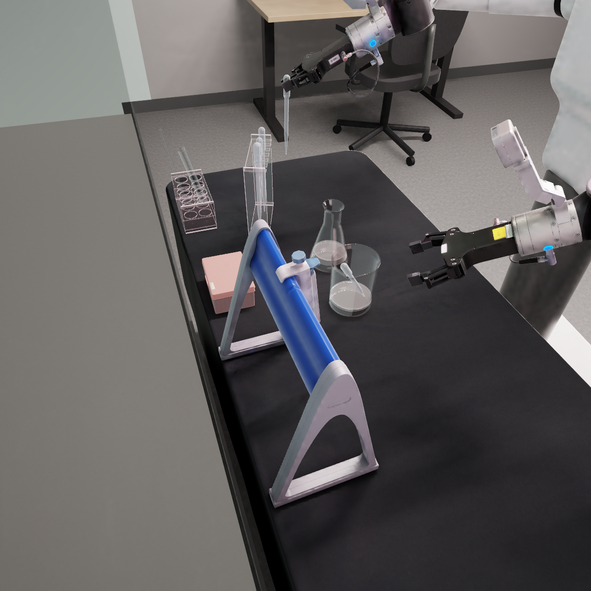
- So is the clear glass beaker near 348,304 further from the camera than 0.6 metres, would you say? Answer in JSON.
- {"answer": true}
- What depth does the camera see point 470,427 at (meters)? Answer in JSON.
- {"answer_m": 0.761}
- Guess how far point 311,533 is from the lens. Measure in meters. Answer in JSON.
- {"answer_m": 0.640}
- Can you estimate how far the clear glass beaker near 348,304 is from point 521,289 (meters)? Answer in JSON.
- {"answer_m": 0.573}
